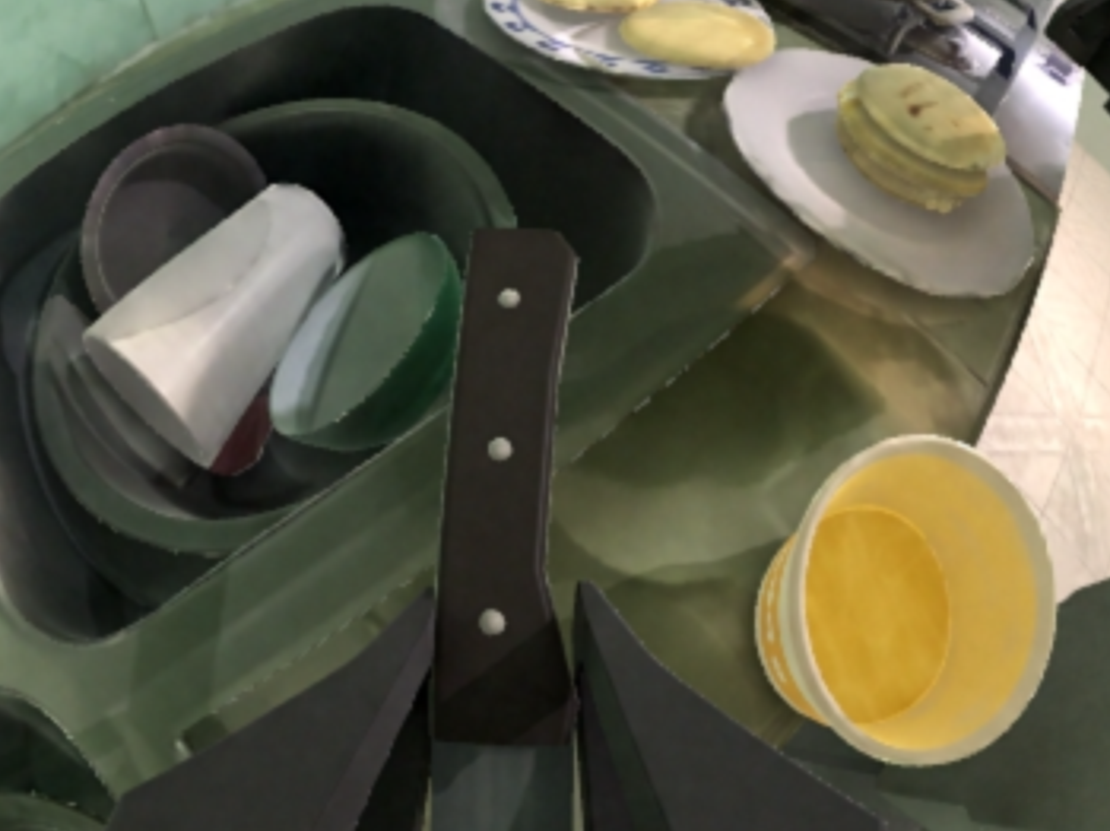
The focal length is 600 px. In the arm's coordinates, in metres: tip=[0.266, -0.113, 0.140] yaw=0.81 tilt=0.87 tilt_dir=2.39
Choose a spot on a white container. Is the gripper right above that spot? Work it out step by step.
White container: at (207, 369)
Where the gripper would land: (515, 635)
Offset right in the picture ≈ -0.183 m
Offset up in the picture ≈ 0.127 m
Picture right, in the arm's axes = (cos(yaw), sin(yaw)) = (cos(0.81), sin(0.81)) = (0.689, 0.724)
Picture up, in the arm's axes = (-sin(yaw), cos(yaw)) = (-0.724, 0.689)
Move = offset right × picture right + offset up × picture up = -0.183 × (0.689, 0.724) + 0.127 × (-0.724, 0.689) = (-0.218, -0.045) m
New position = tip + move = (0.266, -0.113) + (-0.218, -0.045) = (0.048, -0.158) m
Length of the move = √((-0.218)² + (-0.045)²) = 0.223 m
Lined up (within 0.02 m)? 0.223 ≥ 0.02, so no
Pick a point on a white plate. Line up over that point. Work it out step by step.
White plate: at (800, 176)
Where the gripper would land: (515, 635)
Offset right in the picture ≈ 0.143 m
Offset up in the picture ≈ 0.226 m
Picture right, in the arm's axes = (cos(yaw), sin(yaw)) = (cos(0.81), sin(0.81)) = (0.689, 0.724)
Picture up, in the arm's axes = (-sin(yaw), cos(yaw)) = (-0.724, 0.689)
Move = offset right × picture right + offset up × picture up = 0.143 × (0.689, 0.724) + 0.226 × (-0.724, 0.689) = (-0.065, 0.259) m
New position = tip + move = (0.266, -0.113) + (-0.065, 0.259) = (0.201, 0.146) m
Length of the move = √((-0.065)² + 0.259²) = 0.267 m
Lined up already (within 0.02 m)? 0.267 ≥ 0.02, so no
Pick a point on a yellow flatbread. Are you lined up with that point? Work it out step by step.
Yellow flatbread: at (918, 198)
Where the gripper would land: (515, 635)
Offset right in the picture ≈ 0.222 m
Offset up in the picture ≈ 0.221 m
Picture right, in the arm's axes = (cos(yaw), sin(yaw)) = (cos(0.81), sin(0.81)) = (0.689, 0.724)
Picture up, in the arm's axes = (-sin(yaw), cos(yaw)) = (-0.724, 0.689)
Move = offset right × picture right + offset up × picture up = 0.222 × (0.689, 0.724) + 0.221 × (-0.724, 0.689) = (-0.007, 0.313) m
New position = tip + move = (0.266, -0.113) + (-0.007, 0.313) = (0.259, 0.200) m
Length of the move = √((-0.007)² + 0.313²) = 0.313 m
Lined up (within 0.02 m)? 0.313 ≥ 0.02, so no
